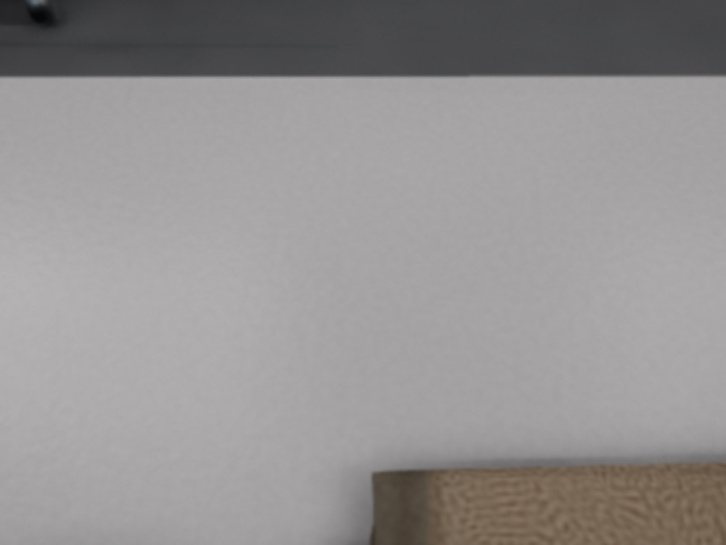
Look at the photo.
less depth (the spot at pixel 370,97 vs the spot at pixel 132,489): The spot at pixel 132,489
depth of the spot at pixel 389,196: 259 mm
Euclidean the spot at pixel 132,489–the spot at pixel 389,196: 104 mm
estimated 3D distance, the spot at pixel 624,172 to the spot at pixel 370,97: 81 mm
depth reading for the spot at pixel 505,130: 273 mm
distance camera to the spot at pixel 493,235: 249 mm
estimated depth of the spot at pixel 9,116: 286 mm
